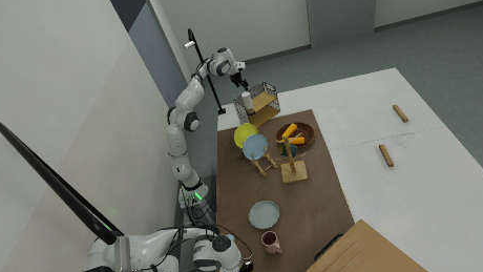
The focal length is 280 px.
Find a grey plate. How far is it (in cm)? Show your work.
Position in the image: (261, 216)
Edges: (248, 214), (279, 214)
Size in the image = 279 - 248 = 31 px
Actual size ≈ 18.5 cm
Depth = focal length × actual size / size in the image = 280 × 18.5 / 31 = 167.1 cm
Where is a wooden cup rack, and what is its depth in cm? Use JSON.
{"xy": [291, 170], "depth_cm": 188.8}
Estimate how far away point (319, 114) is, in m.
2.256
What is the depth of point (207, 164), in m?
3.176
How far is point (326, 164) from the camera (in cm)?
188.4
